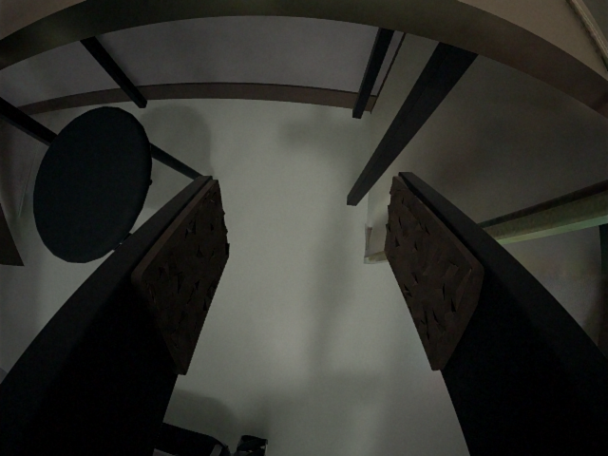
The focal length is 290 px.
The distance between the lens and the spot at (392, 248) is 7.7 centimeters.
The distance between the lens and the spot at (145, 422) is 3.4 centimeters.
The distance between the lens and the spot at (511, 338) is 2.8 centimeters.
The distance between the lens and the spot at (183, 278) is 5.0 centimeters.
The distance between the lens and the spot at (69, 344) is 2.3 centimeters.
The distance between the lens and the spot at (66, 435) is 1.8 centimeters.
